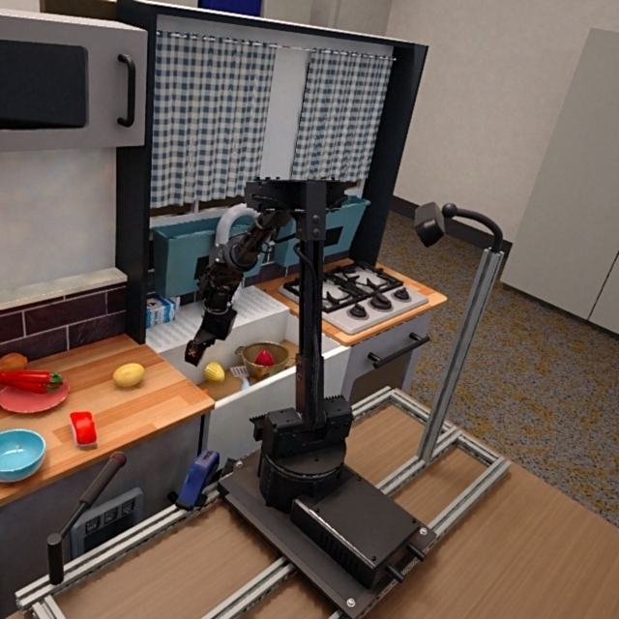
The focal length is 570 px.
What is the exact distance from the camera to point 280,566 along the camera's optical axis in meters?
0.624

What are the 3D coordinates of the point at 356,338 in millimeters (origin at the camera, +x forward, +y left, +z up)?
(1122, -92, -58)

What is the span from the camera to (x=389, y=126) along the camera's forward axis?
1.301 meters

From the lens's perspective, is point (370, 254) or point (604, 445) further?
point (604, 445)

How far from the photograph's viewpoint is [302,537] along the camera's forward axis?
0.637m

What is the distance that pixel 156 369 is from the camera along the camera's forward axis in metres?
0.925

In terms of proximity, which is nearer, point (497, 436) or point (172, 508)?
point (172, 508)

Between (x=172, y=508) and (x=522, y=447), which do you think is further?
(x=522, y=447)

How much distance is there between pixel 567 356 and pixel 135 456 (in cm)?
202.1

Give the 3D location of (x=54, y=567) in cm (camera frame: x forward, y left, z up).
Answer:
(54.3, 24.3, -24.6)

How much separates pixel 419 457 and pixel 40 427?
20.69 inches

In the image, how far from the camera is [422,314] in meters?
1.302

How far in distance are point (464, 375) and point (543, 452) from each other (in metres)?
0.407

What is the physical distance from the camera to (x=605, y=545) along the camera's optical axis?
74.8 cm

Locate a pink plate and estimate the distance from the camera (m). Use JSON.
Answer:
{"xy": [10, 398], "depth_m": 0.803}

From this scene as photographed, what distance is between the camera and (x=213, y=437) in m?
0.911

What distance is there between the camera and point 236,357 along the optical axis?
1130 mm

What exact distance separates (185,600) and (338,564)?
0.164 m
